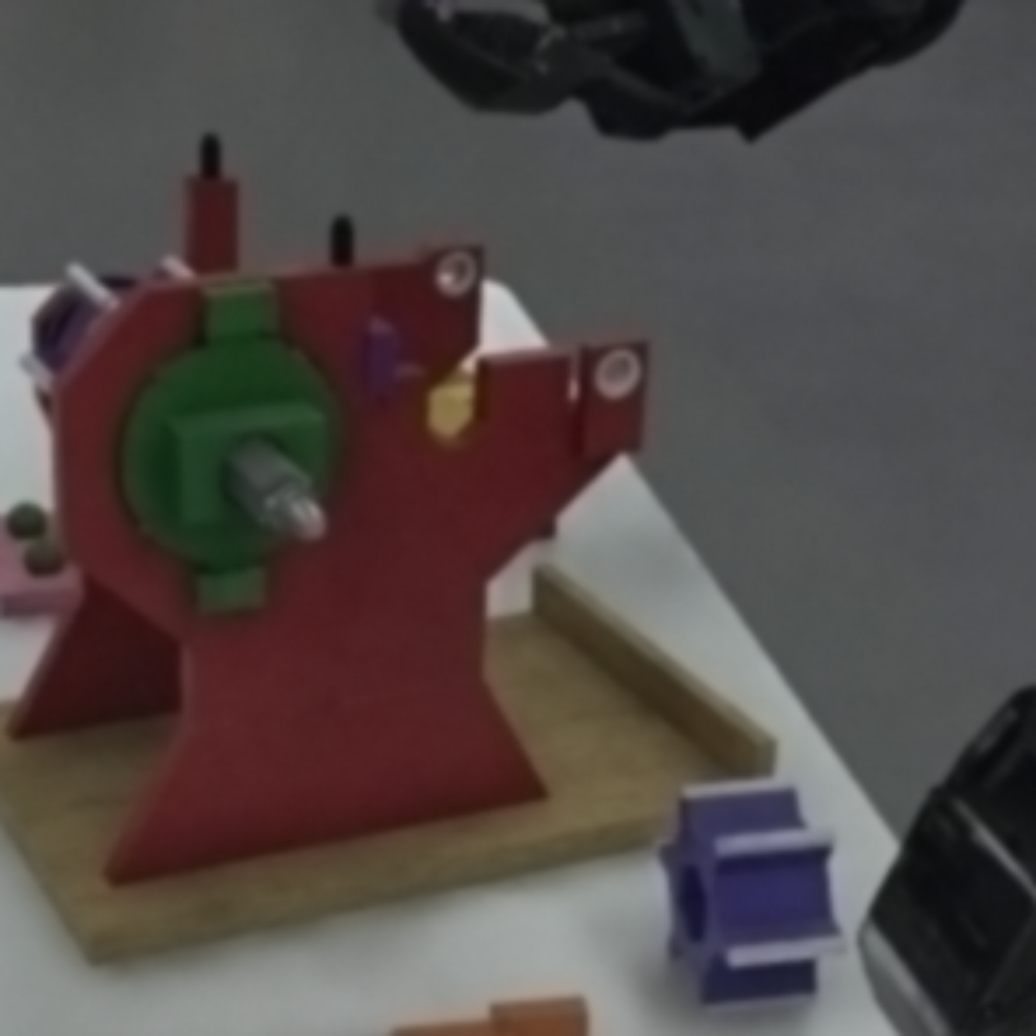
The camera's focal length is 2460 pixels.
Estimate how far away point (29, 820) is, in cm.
83.8
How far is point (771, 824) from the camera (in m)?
0.763
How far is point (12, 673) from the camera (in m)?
0.975
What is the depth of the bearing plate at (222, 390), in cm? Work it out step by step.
Physical size ≈ 7.2 cm
Opposite edges: (144, 531), (311, 364)
Size in pixels = sqrt((311 - 144)^2 + (531 - 364)^2) = 236 px
Depth = focal length * physical size / size in pixels = 2460 * 7.2 / 236 = 75.1 cm
